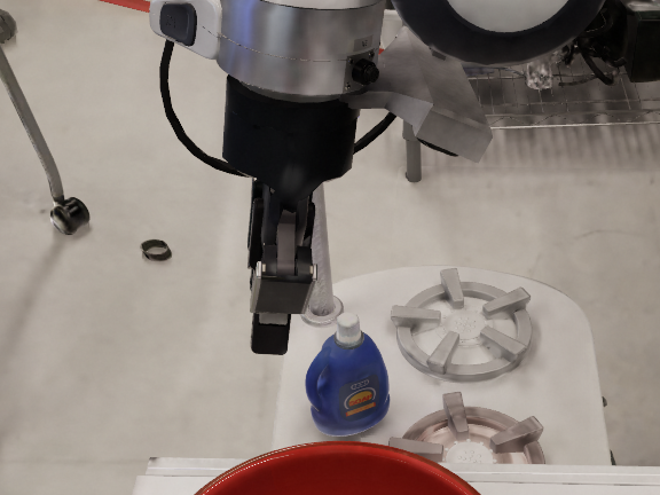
**Need the camera-distance difference: the surface at column 513, row 308 minus the surface at column 199, row 23. Give it in m. Format: JSON**
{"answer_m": 0.56}

**Which is nearer to the camera, would you say: the surface at column 617, row 296 or the surface at column 529, row 317? Format: JSON**
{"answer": "surface at column 529, row 317"}

**What's the straight distance from the blue bottle at column 335, row 371 over to the surface at column 437, row 337? Give it in m. Format: JSON**
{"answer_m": 0.16}

**Which is at less depth: the surface at column 501, row 269 or the surface at column 437, row 337? Format: JSON**
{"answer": "surface at column 437, row 337"}

**From where this photo was taken, how far away is the blue bottle at column 335, row 371? Give it in m. Format: JSON**
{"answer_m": 1.09}

